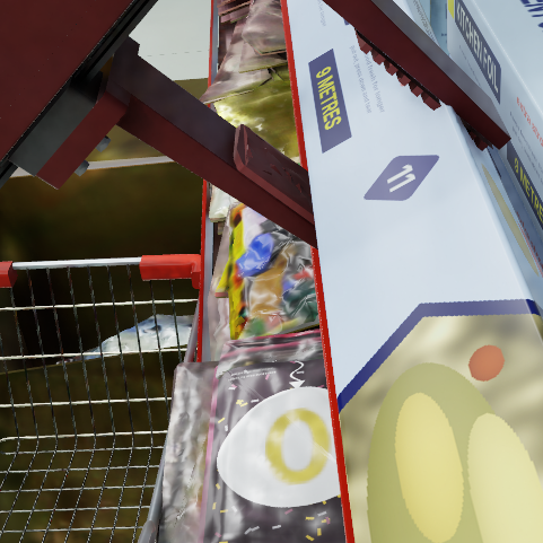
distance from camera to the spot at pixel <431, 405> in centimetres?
15.9 cm.

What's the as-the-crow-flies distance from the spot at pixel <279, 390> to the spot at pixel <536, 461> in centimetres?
60.0 cm.

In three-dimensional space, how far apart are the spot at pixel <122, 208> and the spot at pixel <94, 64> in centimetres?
152.6 cm.

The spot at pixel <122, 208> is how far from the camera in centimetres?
172.2 cm.

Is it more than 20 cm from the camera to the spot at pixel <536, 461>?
No.

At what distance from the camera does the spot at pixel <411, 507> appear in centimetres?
14.7 cm.

